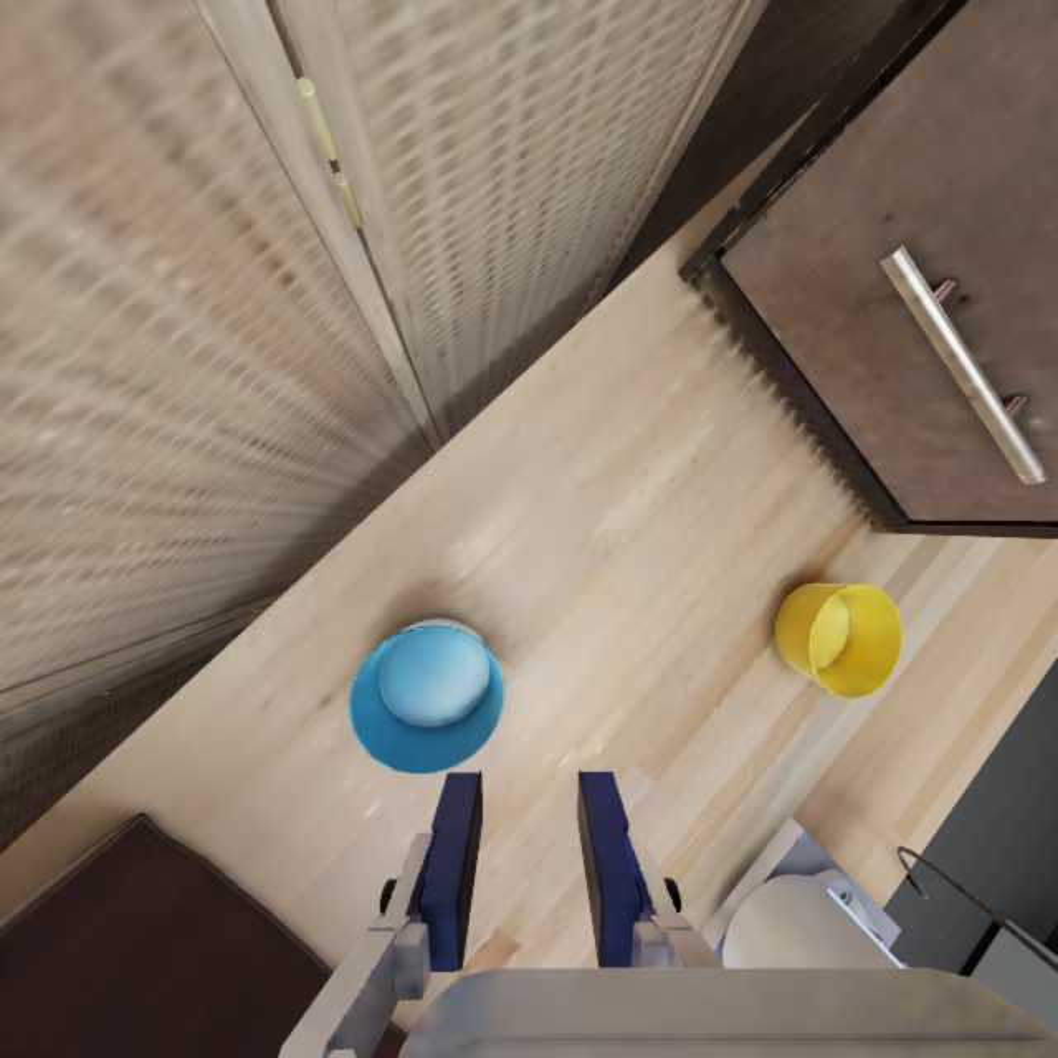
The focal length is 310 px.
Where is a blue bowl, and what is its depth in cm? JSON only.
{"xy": [407, 716], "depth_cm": 28.2}
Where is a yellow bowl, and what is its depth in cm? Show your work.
Position in the image: (867, 652)
Edge pixels: (838, 583), (838, 697)
Size in the image = 697 - 583 = 114 px
Real size ≈ 11.5 cm
Distance from the camera = focal length * real size / size in the image = 310 * 11.5 / 114 = 31.3 cm
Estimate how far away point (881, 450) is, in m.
0.305
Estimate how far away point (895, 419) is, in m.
0.279
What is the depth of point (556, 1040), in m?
0.034
